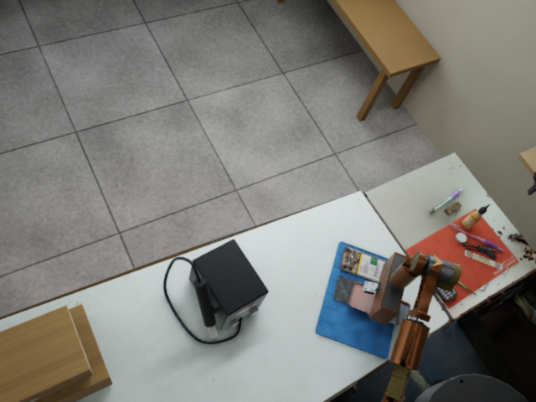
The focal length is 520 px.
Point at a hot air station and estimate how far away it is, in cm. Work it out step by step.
Position in the image: (244, 293)
Opposite edges: (175, 317), (252, 266)
Apparent span = √((252 - 175)² + (317 - 266)²) = 92 px
Actual span ≈ 23.3 cm
Depth = focal length · actual span / apparent span = 520 · 23.3 / 92 = 131.7 cm
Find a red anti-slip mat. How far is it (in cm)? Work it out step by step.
Position in the image: (474, 275)
Opposite edges: (443, 227), (482, 286)
Apparent span = √((482 - 443)² + (286 - 227)²) = 71 px
Actual span ≈ 20.0 cm
Depth = focal length · actual span / apparent span = 520 · 20.0 / 71 = 146.5 cm
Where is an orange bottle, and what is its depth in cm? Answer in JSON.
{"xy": [465, 224], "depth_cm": 157.4}
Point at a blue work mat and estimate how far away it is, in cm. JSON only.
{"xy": [370, 335], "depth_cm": 137.2}
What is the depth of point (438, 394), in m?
1.953
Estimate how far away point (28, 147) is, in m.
2.507
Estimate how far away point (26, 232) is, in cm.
230.8
